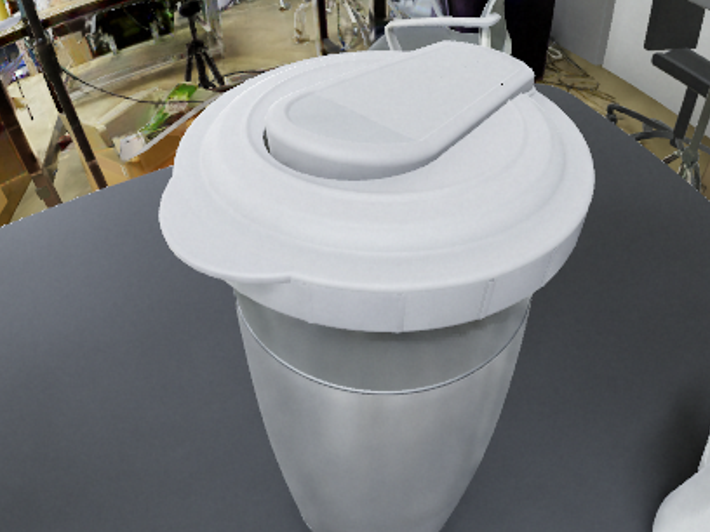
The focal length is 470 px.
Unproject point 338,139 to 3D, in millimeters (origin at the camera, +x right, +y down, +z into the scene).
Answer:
(-3, -21, 75)

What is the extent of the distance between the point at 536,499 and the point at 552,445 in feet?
0.127

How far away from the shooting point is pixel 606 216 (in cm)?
42.0

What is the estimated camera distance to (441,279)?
0.212 ft

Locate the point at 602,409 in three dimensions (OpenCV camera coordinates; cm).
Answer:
(17.3, 9.8, 28.6)

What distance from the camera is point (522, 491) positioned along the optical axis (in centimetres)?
25.3

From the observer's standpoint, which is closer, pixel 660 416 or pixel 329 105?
pixel 329 105

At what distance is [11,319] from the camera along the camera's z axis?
354 mm

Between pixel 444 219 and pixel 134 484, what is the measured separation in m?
0.287

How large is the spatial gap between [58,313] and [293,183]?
0.382 m

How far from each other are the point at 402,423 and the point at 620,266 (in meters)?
0.355

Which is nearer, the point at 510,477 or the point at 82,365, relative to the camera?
the point at 510,477

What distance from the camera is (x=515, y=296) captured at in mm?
72

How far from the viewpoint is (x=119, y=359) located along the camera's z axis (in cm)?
32.7

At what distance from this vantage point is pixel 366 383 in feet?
0.306

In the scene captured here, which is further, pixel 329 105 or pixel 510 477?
pixel 510 477

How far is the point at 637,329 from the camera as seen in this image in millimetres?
329
